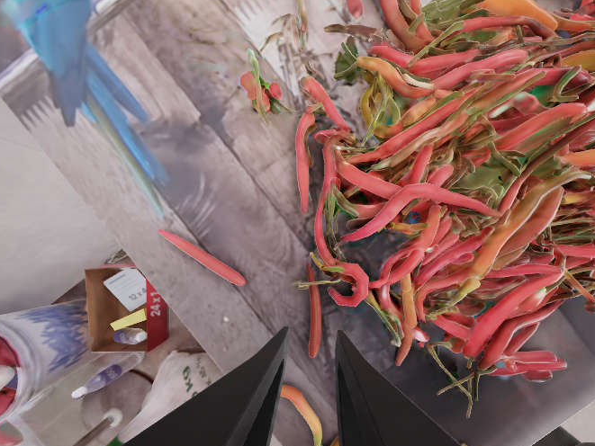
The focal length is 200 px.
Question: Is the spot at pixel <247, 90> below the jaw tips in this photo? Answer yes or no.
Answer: No

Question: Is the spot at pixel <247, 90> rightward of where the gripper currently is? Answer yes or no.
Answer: No

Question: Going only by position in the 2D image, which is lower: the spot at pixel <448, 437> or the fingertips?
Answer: The spot at pixel <448, 437>

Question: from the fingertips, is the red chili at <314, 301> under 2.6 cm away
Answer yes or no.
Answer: No

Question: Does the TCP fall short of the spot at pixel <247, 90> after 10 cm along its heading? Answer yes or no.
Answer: No

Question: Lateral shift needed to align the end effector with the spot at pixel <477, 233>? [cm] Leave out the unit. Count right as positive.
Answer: 10.0

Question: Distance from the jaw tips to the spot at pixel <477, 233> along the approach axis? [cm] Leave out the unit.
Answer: 3.1

